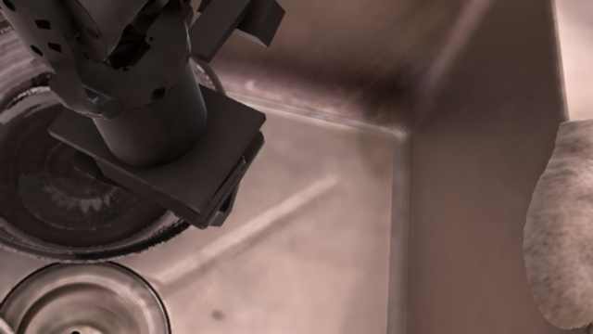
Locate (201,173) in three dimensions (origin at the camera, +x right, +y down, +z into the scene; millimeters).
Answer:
(-50, 3, 391)

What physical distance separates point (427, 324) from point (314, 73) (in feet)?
0.71

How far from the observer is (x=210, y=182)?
1.273 ft

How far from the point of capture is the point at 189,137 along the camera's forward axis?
0.39 m

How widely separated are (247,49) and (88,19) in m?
0.30

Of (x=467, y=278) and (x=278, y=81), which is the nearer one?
(x=467, y=278)

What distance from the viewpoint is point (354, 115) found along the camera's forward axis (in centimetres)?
62.7

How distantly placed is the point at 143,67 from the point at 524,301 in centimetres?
21.8

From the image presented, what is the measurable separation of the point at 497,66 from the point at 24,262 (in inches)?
13.39

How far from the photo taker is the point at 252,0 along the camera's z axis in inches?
16.93

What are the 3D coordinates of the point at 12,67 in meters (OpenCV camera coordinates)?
(-0.208, -0.073, 0.549)

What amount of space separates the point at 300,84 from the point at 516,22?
19.8 cm

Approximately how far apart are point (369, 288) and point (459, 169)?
0.375 ft

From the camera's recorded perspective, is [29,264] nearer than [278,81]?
Yes

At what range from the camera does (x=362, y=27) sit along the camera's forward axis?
54.7 cm

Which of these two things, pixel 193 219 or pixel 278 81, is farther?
pixel 278 81

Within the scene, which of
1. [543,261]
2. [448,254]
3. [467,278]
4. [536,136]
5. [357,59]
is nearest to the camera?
[543,261]

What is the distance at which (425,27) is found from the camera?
21.30 inches

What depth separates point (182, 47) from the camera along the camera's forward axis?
0.35 metres

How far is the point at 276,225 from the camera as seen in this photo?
0.56 metres

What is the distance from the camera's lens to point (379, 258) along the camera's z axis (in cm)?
56.5

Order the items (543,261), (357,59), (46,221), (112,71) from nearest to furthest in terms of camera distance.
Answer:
(543,261) < (112,71) < (46,221) < (357,59)

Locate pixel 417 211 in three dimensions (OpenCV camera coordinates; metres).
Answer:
(0.092, 0.034, 0.567)
